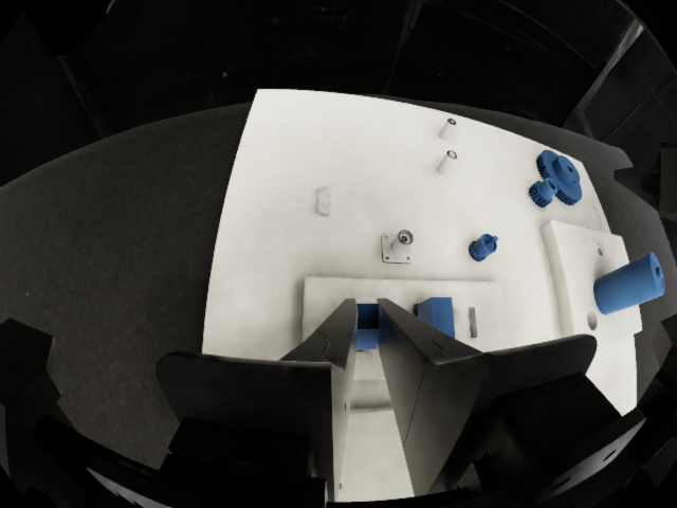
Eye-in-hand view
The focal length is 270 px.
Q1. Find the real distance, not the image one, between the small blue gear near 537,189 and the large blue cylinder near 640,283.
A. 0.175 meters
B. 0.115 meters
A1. B. 0.115 meters

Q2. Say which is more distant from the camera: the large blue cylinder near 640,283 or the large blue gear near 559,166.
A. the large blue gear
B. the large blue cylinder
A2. A. the large blue gear

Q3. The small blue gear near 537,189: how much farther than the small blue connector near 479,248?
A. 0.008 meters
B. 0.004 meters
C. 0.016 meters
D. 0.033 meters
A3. D. 0.033 meters

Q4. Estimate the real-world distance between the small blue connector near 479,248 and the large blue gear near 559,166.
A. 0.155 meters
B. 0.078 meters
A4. A. 0.155 meters

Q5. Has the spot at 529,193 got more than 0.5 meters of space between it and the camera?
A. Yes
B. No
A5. B. No

